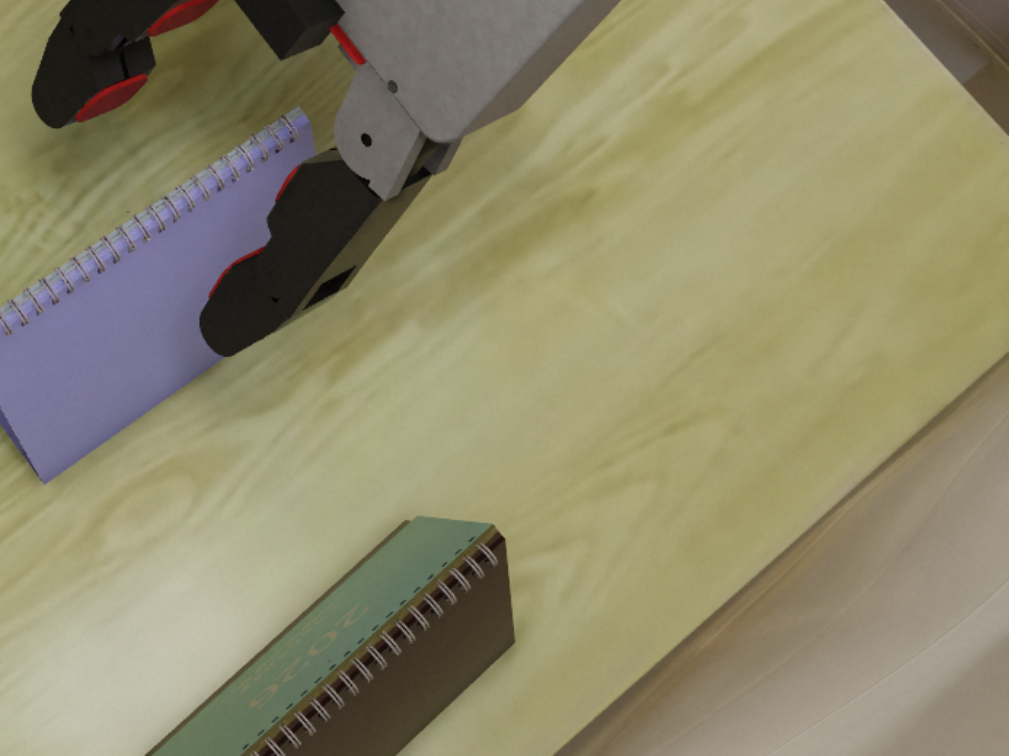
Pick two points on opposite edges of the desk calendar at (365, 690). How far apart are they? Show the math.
Physical size ≈ 8.8 cm
Endpoints: (298, 616), (410, 741)
Size in the image = √((410 − 298)² + (741 − 616)²) = 168 px
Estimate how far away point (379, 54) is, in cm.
84.6
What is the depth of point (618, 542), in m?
1.14
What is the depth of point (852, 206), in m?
1.22
